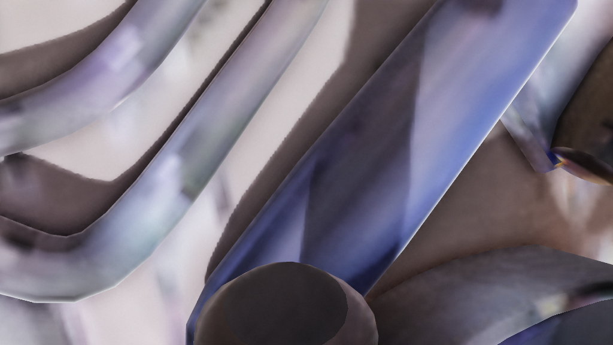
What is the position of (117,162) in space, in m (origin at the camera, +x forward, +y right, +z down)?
(0.178, -0.049, -0.003)

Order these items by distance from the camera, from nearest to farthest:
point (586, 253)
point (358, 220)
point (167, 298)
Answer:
1. point (358, 220)
2. point (167, 298)
3. point (586, 253)

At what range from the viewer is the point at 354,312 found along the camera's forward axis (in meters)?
0.078

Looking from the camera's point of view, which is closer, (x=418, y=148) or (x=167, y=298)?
(x=418, y=148)

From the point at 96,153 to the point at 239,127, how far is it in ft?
0.124

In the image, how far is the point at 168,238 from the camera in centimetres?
18.5

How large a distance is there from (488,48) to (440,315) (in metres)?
0.070

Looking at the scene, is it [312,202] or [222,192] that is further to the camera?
[222,192]

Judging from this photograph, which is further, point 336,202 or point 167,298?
point 167,298

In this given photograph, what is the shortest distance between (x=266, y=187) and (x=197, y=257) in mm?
27

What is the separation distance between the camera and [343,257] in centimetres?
16.3

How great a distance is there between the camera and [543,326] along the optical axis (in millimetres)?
172

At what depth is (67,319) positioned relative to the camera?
0.581ft

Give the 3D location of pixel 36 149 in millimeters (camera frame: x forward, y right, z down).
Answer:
(171, -68, -6)

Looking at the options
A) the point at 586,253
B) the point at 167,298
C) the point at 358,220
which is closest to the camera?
the point at 358,220

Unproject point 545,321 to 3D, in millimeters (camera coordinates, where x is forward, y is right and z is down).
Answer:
(172, 60, 37)

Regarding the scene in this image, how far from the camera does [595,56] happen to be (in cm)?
21.9

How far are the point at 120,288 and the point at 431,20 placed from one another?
0.354 feet

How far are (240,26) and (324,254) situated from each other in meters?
0.068

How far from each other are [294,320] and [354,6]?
0.140m

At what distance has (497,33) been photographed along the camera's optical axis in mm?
169

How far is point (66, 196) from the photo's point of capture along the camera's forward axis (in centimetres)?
17.4

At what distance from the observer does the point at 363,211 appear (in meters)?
0.163
